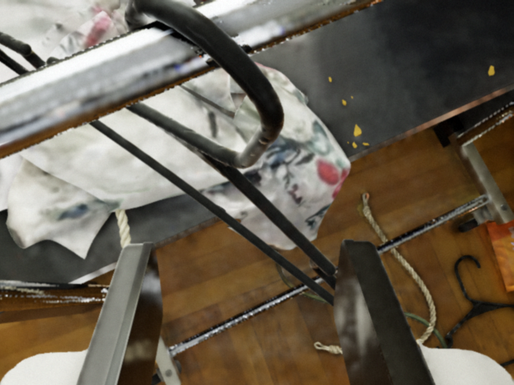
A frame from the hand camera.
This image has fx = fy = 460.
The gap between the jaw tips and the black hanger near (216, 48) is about 5 cm.
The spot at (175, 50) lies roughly 6 cm from the fingertips.
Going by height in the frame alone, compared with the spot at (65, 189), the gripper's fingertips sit lower.
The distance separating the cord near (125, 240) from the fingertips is 44 cm.
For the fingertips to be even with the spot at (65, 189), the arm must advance 36 cm.
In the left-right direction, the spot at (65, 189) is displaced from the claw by 19 cm left.
